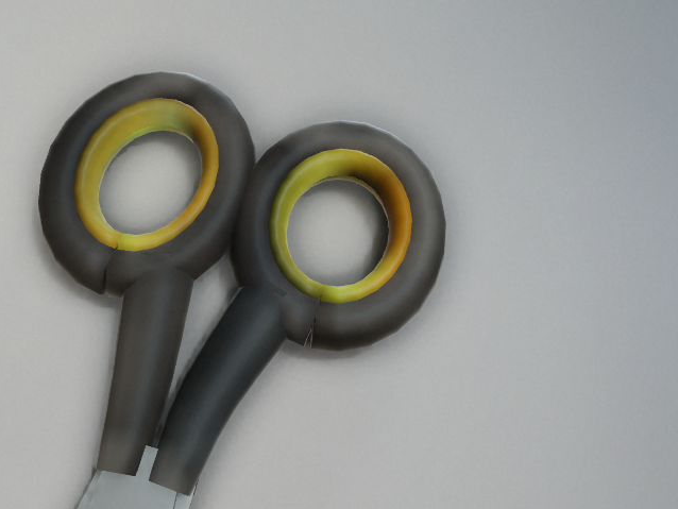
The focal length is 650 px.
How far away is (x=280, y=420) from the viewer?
4.13 inches

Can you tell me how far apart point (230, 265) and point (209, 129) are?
0.96 inches

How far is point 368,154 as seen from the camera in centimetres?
11.5

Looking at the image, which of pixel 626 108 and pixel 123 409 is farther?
pixel 626 108

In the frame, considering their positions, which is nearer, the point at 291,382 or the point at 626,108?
the point at 291,382

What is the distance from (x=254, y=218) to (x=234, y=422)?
0.03m

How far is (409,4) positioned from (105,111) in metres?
0.07

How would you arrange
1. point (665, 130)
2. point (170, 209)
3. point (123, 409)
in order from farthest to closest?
point (665, 130)
point (170, 209)
point (123, 409)

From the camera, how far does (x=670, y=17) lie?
0.486 feet

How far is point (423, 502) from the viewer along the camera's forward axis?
10.3cm

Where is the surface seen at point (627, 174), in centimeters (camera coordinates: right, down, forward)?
(5.6, -1.6, 13.1)

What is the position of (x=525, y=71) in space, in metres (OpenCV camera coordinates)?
(0.038, -0.038, 0.138)

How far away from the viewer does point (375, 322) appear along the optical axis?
10.4 centimetres

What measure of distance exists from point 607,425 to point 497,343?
0.070 feet

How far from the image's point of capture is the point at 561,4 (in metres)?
0.15

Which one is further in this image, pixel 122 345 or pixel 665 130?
pixel 665 130

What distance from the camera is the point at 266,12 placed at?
5.33 inches

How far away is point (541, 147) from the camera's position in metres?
0.13

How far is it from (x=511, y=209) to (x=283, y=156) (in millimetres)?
45

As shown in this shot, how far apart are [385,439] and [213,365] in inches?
1.20

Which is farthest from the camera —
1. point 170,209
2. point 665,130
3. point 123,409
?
point 665,130

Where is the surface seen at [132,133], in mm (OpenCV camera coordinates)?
(-38, -22, 115)

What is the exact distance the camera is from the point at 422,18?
0.459 ft
